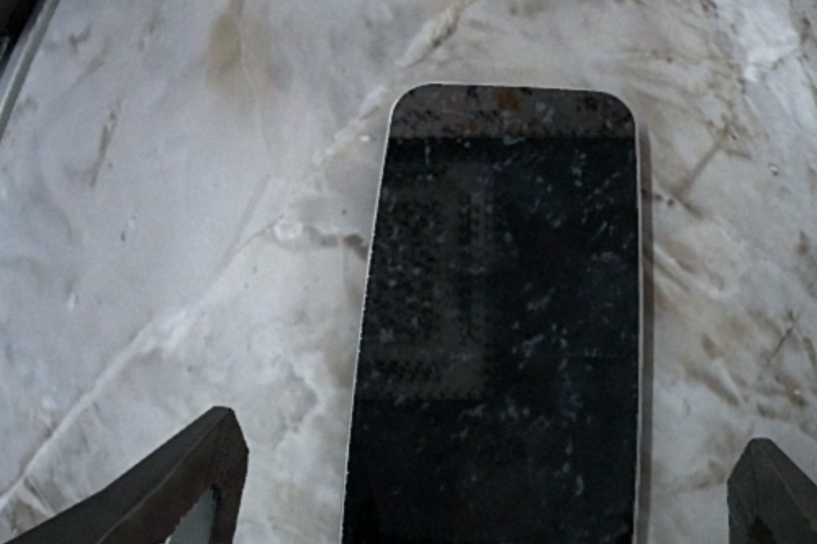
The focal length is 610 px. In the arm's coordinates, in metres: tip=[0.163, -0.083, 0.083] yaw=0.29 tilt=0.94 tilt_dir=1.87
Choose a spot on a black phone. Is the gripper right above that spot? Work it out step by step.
Black phone: at (446, 413)
Going straight down, the gripper lands at: (489, 460)
Offset right in the picture ≈ -0.011 m
Offset up in the picture ≈ 0.011 m
Picture right, in the arm's axes = (cos(yaw), sin(yaw)) = (cos(0.29), sin(0.29)) = (0.958, 0.286)
Picture up, in the arm's axes = (-sin(yaw), cos(yaw)) = (-0.286, 0.958)
Move = offset right × picture right + offset up × picture up = -0.011 × (0.958, 0.286) + 0.011 × (-0.286, 0.958) = (-0.014, 0.007) m
New position = tip + move = (0.163, -0.083) + (-0.014, 0.007) = (0.149, -0.076) m
Length of the move = √((-0.014)² + 0.007²) = 0.016 m
Lined up (within 0.02 m)? 0.016 < 0.02, so yes
